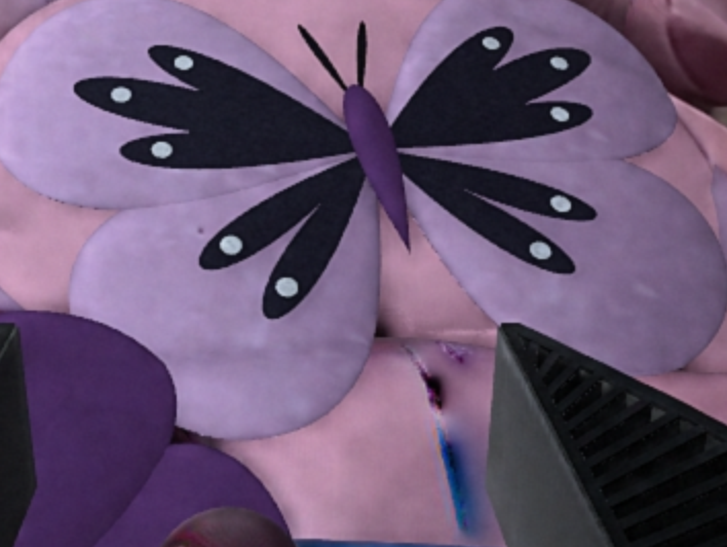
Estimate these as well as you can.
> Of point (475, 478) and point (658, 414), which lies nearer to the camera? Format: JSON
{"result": "point (658, 414)"}
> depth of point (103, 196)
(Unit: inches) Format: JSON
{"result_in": 16.8}
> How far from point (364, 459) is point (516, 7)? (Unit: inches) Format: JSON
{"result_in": 12.7}
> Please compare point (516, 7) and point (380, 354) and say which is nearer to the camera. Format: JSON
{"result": "point (380, 354)"}
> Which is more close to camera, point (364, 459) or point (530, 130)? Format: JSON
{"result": "point (364, 459)"}
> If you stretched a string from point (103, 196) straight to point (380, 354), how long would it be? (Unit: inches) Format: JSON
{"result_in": 5.9}
